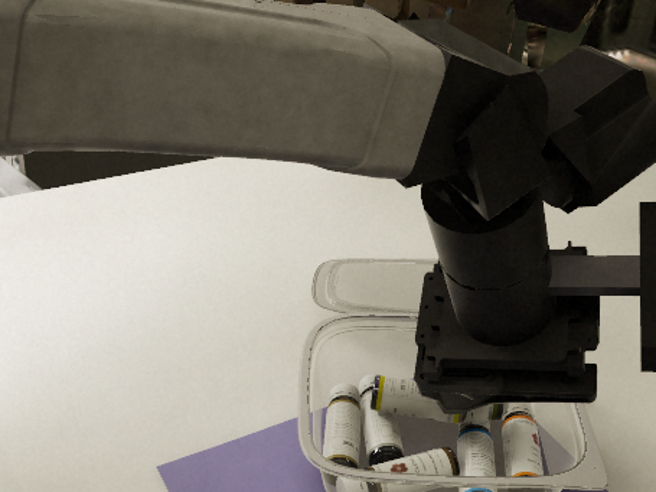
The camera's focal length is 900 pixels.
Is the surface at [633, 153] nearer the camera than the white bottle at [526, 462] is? yes
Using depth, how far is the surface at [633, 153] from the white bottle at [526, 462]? about 9.2 in
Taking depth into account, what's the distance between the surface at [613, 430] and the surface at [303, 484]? about 9.1 in
